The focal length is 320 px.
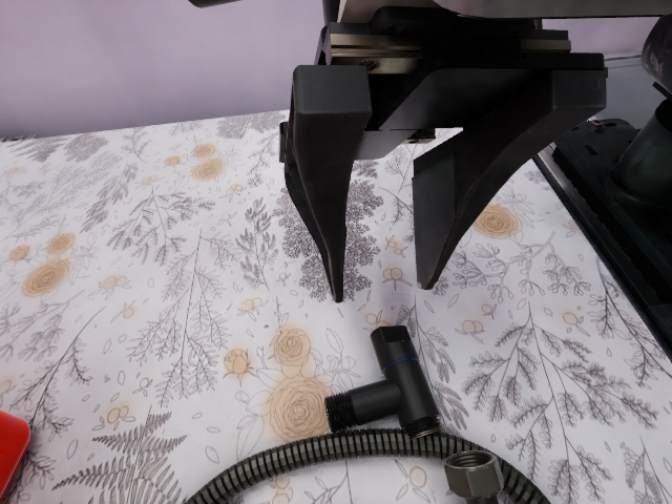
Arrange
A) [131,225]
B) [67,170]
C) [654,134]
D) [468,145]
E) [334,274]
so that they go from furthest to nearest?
[67,170]
[131,225]
[654,134]
[334,274]
[468,145]

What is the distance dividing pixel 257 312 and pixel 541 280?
219 mm

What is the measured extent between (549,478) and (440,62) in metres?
0.21

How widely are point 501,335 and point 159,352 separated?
24.6 cm

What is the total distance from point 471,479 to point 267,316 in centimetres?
16.2

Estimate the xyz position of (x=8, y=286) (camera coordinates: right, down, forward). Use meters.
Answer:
(-0.295, 0.031, 0.288)

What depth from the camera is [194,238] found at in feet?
0.99

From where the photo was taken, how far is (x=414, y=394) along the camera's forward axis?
181mm

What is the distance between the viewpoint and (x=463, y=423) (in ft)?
0.63

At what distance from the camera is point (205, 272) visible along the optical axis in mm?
278

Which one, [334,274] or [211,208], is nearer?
[334,274]

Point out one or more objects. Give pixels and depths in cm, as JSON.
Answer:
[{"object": "hexagonal metallic nut", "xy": [481, 481], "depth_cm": 14.4}, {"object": "dark grey shower hose", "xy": [314, 450], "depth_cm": 17.8}, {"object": "black angle valve", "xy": [398, 354], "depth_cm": 19.4}]

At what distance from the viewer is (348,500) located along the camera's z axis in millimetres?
174

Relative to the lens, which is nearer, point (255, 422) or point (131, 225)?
point (255, 422)

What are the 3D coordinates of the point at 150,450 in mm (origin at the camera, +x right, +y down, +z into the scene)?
(-115, 123, 198)

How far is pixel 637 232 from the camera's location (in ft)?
0.79

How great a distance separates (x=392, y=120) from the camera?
0.13 meters

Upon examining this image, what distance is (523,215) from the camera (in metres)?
0.28
